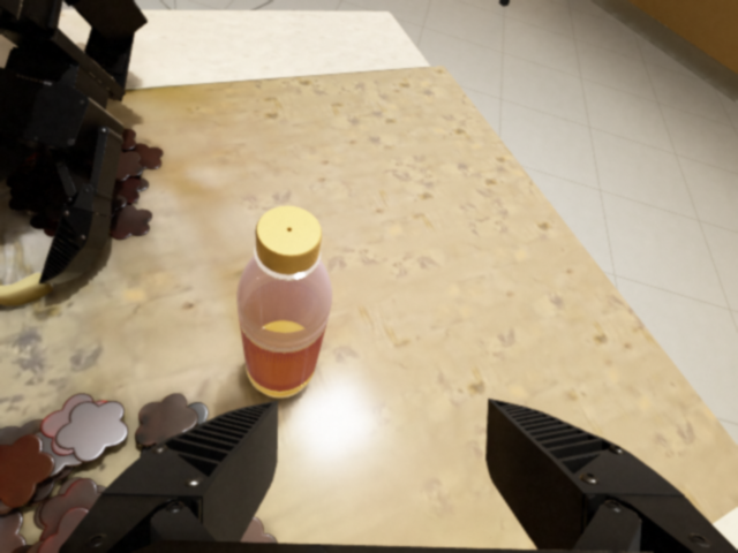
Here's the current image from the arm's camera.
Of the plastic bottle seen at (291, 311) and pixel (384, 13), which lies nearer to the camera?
plastic bottle seen at (291, 311)

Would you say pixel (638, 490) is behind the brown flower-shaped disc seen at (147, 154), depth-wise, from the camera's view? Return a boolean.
false

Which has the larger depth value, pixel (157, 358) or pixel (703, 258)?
pixel (703, 258)

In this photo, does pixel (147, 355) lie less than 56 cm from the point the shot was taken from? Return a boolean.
true

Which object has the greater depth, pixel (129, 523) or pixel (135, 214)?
pixel (135, 214)

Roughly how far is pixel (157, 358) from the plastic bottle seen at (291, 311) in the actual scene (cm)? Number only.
17.6

